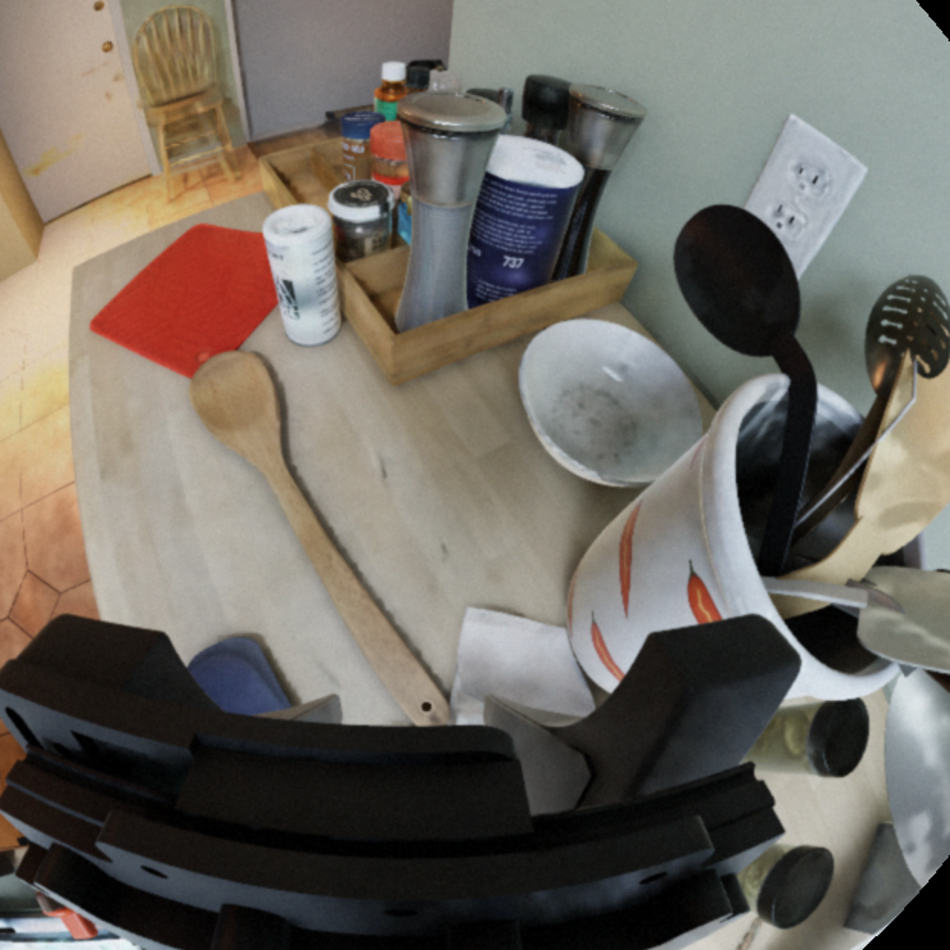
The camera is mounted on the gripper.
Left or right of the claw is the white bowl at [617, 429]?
Right
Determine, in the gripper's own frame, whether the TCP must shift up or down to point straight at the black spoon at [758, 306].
Up
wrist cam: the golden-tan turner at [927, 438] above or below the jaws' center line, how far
9.5 centimetres up
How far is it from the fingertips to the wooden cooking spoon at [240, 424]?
About 24.6 centimetres
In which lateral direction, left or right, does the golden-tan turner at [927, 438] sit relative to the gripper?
Right
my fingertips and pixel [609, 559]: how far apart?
About 13.1 centimetres
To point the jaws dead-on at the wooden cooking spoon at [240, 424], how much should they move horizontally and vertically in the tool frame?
12.7 centimetres left / 4.1 centimetres up
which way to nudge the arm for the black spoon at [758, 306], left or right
Right
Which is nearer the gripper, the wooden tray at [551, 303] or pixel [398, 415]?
Pixel [398, 415]
